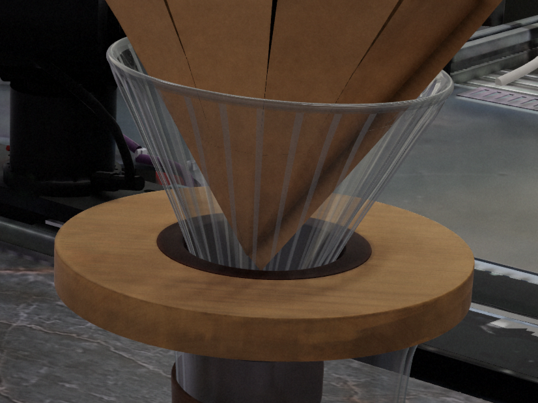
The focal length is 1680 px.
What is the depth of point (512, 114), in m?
1.25
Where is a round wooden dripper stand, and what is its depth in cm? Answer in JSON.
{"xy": [192, 299], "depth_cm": 43.6}
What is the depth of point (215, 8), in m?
0.44
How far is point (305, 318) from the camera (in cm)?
42.6
